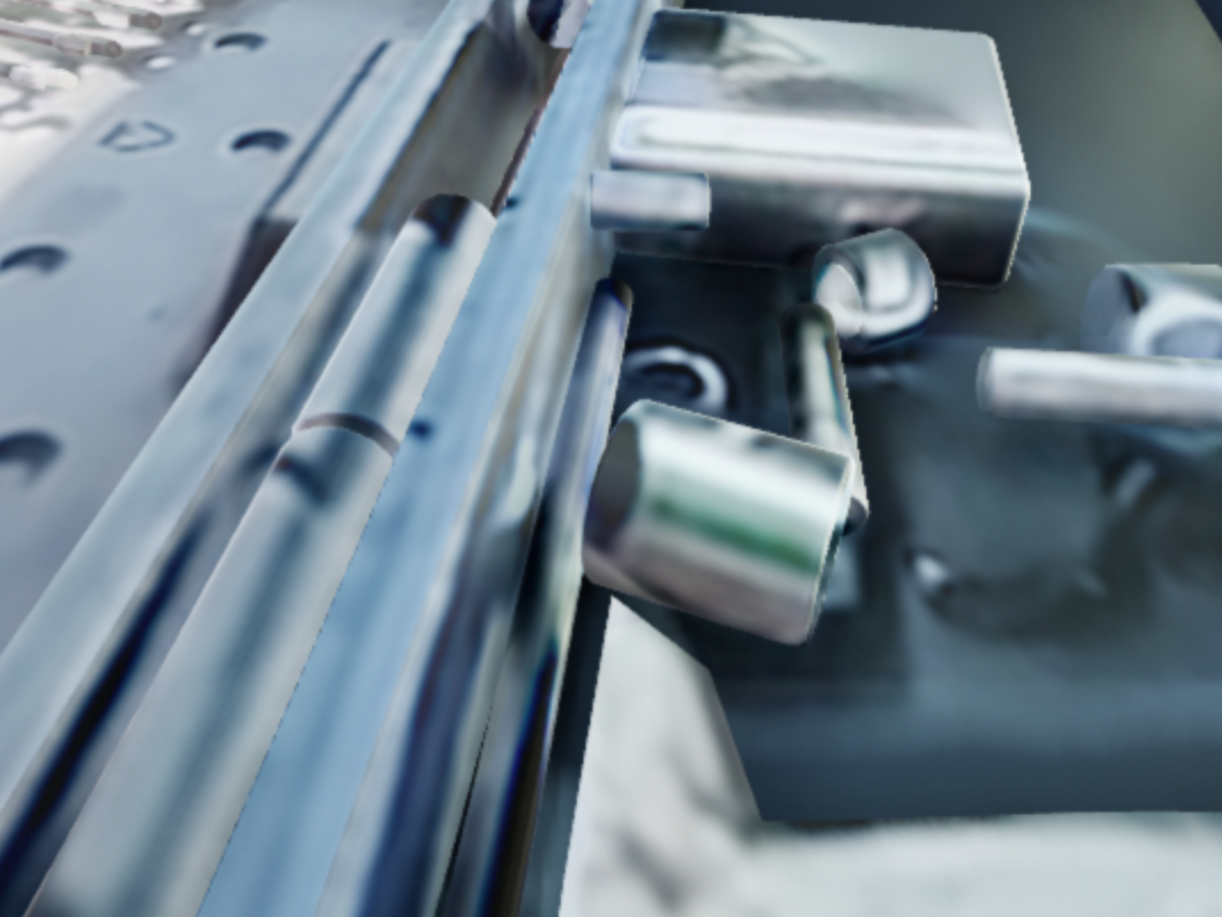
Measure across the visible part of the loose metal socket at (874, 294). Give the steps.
Physical size ≈ 1.9 cm
Edges: (856, 237), (891, 344)
Size in the image = sqrt((891 - 856)^2 + (344 - 237)^2) = 113 px
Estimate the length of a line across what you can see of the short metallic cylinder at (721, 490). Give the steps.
Physical size ≈ 2.5 cm
Edges: (688, 613), (740, 424)
Size in the image = sqrt((740 - 688)^2 + (613 - 424)^2) = 196 px
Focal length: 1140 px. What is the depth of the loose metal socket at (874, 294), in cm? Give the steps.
Depth = focal length * physical size / size in the image = 1140 * 1.9 / 113 = 19.2 cm
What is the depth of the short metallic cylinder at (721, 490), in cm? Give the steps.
Depth = focal length * physical size / size in the image = 1140 * 2.5 / 196 = 14.5 cm
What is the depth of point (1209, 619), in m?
0.159
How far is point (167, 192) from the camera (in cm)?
25.5
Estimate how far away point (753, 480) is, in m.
0.142
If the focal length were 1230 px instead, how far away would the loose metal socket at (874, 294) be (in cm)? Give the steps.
Depth = focal length * physical size / size in the image = 1230 * 1.9 / 113 = 20.7 cm
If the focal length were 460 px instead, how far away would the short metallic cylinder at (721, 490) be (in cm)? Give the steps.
Depth = focal length * physical size / size in the image = 460 * 2.5 / 196 = 5.9 cm
